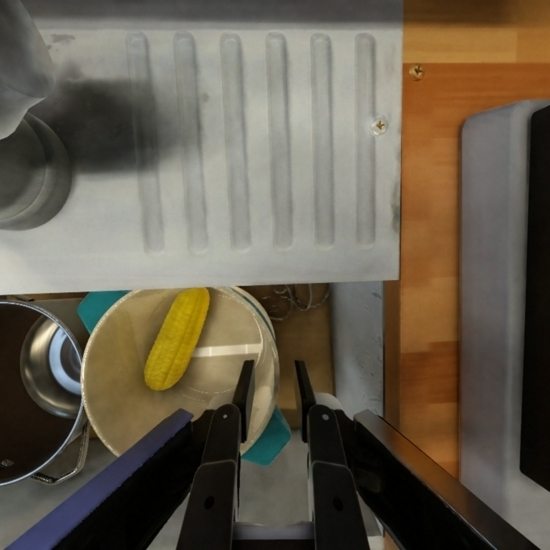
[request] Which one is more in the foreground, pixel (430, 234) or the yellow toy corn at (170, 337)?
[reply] Pixel (430, 234)
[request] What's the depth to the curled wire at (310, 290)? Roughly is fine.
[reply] Around 16 centimeters
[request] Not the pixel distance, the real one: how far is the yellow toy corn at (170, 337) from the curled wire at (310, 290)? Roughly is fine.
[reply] Around 12 centimeters
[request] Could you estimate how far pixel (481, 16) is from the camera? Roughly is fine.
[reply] Around 7 centimeters
